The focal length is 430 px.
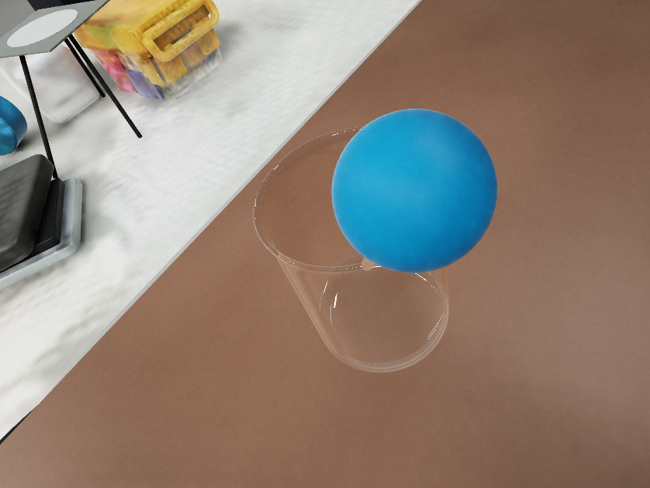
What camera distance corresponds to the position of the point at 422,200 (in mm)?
75

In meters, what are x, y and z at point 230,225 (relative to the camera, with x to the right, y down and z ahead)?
(-0.083, -0.017, 0.387)

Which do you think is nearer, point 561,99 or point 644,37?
point 561,99

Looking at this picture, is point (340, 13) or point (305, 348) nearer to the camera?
point (305, 348)

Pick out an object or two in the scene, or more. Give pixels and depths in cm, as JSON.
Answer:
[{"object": "toolbox", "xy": [168, 19], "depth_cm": 50.8}, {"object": "blue sphere", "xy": [413, 211], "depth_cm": 7.6}, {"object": "grey square panel", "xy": [43, 23], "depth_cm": 48.8}, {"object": "black stand", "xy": [38, 114], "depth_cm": 49.7}]

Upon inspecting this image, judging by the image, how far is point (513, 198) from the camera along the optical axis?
1.074ft

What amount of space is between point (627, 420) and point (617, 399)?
0.011 m

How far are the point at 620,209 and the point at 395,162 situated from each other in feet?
0.973

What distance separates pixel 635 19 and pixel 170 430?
565 millimetres

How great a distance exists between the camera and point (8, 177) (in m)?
0.464

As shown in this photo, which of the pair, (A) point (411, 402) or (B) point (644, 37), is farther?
(B) point (644, 37)

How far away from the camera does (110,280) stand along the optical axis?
0.393 metres

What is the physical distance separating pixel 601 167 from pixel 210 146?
15.00 inches

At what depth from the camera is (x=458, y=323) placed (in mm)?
277

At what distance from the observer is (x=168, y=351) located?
321 millimetres

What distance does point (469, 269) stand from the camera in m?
0.299

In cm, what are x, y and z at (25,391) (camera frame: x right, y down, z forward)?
(-22.8, 11.2, 34.1)

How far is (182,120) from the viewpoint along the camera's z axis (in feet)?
1.757
